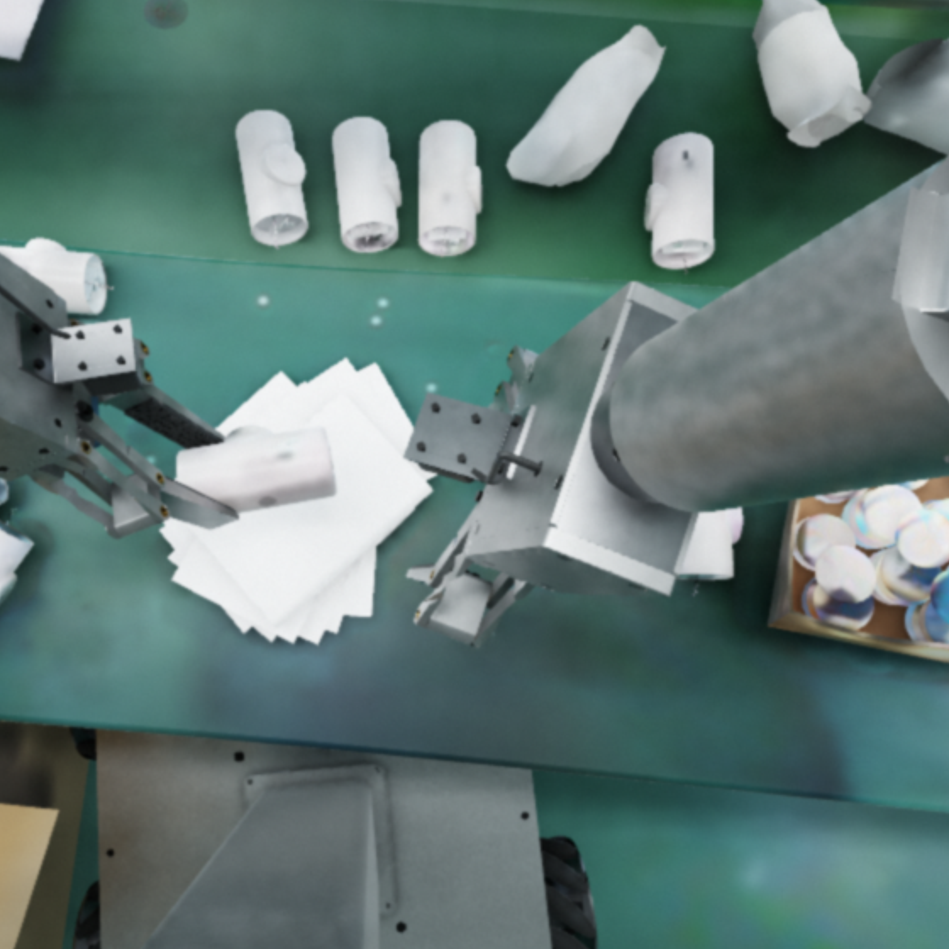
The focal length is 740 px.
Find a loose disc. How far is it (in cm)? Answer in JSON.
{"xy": [900, 502], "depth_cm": 53.2}
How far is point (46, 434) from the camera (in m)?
0.30
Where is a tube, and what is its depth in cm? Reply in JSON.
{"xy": [304, 458], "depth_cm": 44.1}
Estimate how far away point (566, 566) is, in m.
0.21
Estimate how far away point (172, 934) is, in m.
0.46
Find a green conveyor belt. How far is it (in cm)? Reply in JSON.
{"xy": [746, 11], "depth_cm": 64.7}
